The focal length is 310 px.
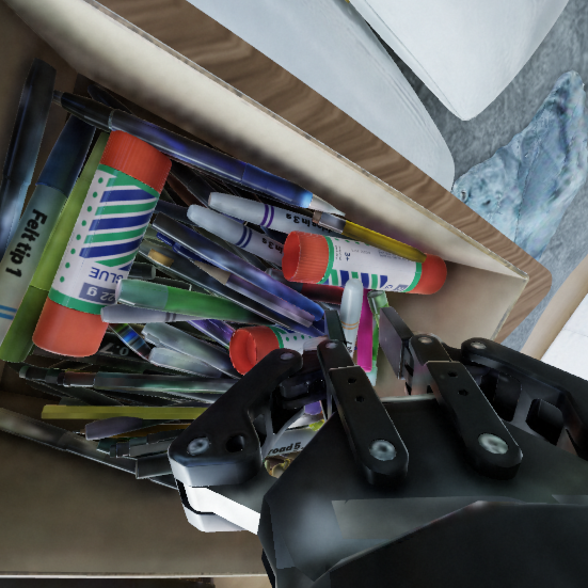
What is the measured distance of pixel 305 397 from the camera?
12.0 cm

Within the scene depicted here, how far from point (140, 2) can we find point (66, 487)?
0.836ft

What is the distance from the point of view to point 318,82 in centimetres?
49.9

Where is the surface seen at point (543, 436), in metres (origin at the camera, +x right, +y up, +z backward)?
(0.083, -0.047, -0.097)

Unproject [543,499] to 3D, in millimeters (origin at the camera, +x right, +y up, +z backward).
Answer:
(52, -43, -60)

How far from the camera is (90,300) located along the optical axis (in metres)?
0.14

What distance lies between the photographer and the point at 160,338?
17.1 centimetres

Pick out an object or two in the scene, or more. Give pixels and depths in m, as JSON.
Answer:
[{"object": "glue stick", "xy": [126, 216], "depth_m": 0.141}, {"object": "blue capped marker", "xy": [3, 315], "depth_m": 0.134}]

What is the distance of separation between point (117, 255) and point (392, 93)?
1.953 feet

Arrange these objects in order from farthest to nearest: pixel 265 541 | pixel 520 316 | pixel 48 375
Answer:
pixel 520 316, pixel 48 375, pixel 265 541

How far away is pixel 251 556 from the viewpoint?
163mm

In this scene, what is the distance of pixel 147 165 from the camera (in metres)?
0.14

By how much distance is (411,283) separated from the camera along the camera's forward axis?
0.18 m

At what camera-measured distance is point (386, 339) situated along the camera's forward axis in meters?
0.15

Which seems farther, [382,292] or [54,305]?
[382,292]

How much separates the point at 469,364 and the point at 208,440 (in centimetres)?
9.7

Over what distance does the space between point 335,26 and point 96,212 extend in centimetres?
54.2

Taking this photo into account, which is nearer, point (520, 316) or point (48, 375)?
point (48, 375)
